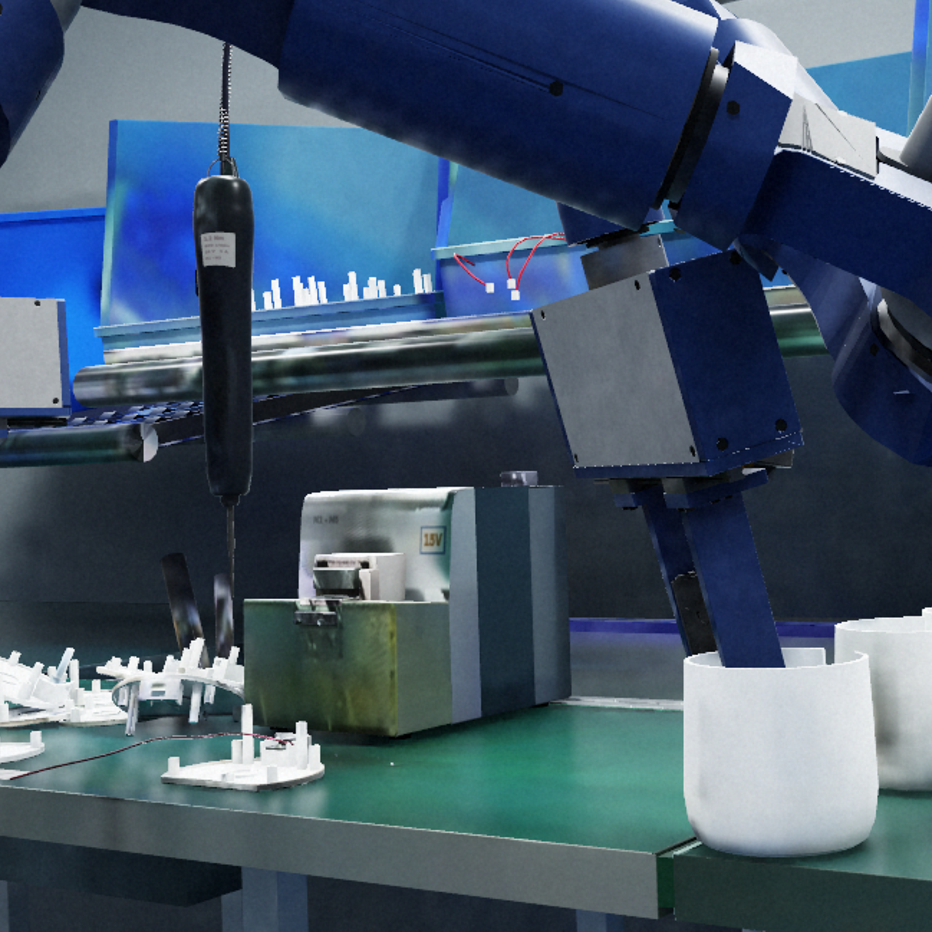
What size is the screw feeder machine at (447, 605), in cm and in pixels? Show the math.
Actual size: about 21.3 cm
Edge pixels: (244, 612), (568, 601)
Size in the image = sqrt((568 - 244)^2 + (612 - 601)^2) = 324 px
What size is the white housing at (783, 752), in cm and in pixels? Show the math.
Actual size: about 7.8 cm
Edge pixels: (683, 752), (875, 752)
Size in the image = 875 - 683 = 192 px
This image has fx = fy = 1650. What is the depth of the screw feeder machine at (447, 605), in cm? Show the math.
Distance from the camera = focal length * actual size / size in the image = 1650 * 21.3 / 324 = 108.5 cm
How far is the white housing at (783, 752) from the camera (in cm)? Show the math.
Distance from the camera = focal length * actual size / size in the image = 1650 * 7.8 / 192 = 67.0 cm
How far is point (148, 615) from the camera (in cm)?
200.5
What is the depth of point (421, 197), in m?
1.790
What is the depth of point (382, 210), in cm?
172.9
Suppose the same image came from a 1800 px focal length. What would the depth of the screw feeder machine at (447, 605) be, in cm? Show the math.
Distance from the camera = focal length * actual size / size in the image = 1800 * 21.3 / 324 = 118.3 cm
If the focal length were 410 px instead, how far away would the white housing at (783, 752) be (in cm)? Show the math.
Distance from the camera = focal length * actual size / size in the image = 410 * 7.8 / 192 = 16.7 cm
